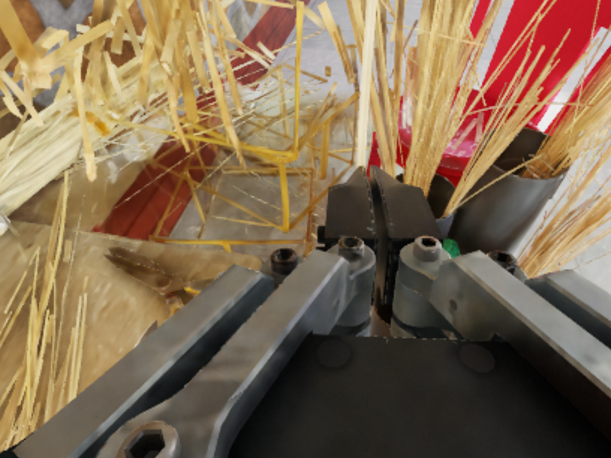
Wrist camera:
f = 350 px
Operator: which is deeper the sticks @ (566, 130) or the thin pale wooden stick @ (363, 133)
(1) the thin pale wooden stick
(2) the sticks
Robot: 2
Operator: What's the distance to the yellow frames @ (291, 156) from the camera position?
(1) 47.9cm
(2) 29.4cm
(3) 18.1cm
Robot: 1
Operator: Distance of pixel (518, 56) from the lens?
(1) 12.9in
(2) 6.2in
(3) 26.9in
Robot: 3
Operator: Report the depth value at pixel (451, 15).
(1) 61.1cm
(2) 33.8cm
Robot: 2
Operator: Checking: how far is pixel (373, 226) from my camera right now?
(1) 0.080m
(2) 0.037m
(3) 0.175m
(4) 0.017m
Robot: 1
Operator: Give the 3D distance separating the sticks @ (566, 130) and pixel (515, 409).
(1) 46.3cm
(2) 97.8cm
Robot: 1
